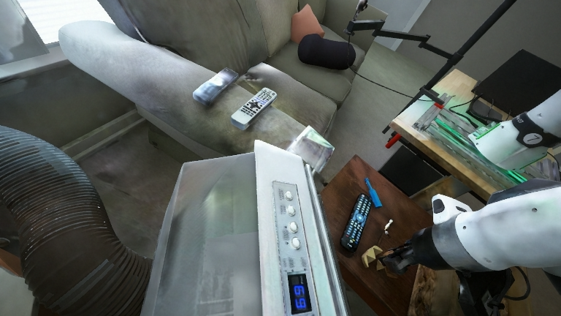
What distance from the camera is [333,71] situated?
4.860 ft

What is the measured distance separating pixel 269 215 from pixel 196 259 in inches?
4.35

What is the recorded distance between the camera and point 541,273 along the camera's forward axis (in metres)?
1.440

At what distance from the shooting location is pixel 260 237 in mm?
259

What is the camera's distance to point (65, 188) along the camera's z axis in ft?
1.421

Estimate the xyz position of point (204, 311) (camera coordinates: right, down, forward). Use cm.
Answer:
(-8.7, 17.6, 22.7)

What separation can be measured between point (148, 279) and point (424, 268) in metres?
0.698

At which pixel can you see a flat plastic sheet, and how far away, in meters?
[305, 145], 0.563 meters

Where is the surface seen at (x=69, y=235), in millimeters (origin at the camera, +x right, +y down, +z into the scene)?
(-401, 147, 378)

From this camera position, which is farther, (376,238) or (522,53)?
(522,53)

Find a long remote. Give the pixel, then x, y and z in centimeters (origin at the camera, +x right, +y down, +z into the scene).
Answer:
(353, 232), at (20.6, 20.8, 55.8)

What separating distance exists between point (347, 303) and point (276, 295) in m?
0.173

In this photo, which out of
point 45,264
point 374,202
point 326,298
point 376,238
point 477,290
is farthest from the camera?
point 374,202

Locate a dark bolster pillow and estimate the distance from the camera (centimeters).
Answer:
[310, 49], 131.3 centimeters

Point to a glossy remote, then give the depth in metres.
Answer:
(218, 85), 0.584 metres

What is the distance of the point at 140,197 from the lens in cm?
103.3

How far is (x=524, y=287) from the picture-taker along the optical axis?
49.9cm

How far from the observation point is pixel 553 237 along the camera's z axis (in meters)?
0.224

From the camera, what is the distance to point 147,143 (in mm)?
1228

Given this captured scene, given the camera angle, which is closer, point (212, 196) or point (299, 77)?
point (212, 196)

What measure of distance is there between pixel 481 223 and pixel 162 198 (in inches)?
47.58
